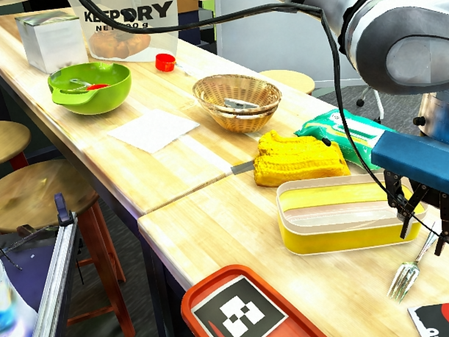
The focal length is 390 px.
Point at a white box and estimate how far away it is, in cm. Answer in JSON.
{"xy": [52, 35], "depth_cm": 114.8}
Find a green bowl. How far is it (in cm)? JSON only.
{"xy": [61, 82], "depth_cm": 99.0}
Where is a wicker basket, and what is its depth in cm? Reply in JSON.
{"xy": [234, 120], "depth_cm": 87.0}
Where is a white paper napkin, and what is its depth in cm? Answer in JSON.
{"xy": [142, 132], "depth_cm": 90.5}
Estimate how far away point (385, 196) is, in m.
0.701
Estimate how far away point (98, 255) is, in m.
1.262
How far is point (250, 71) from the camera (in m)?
1.265
